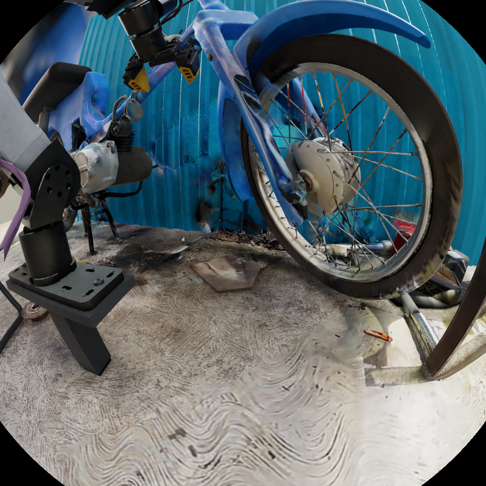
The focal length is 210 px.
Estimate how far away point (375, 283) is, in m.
0.324
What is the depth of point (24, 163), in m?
0.107
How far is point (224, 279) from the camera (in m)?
0.495
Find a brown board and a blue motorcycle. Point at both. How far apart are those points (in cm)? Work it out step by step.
Brown board: pixel (233, 277), depth ~ 50.7 cm
Blue motorcycle: pixel (259, 78), depth ~ 31.8 cm
Gap in the image plane ~ 41.3 cm
Depth gap = 50.7 - 31.8 = 18.9 cm
Total distance = sqrt(gap in the image plane**2 + depth gap**2) = sqrt(41.3**2 + 18.9**2) = 45.4 cm
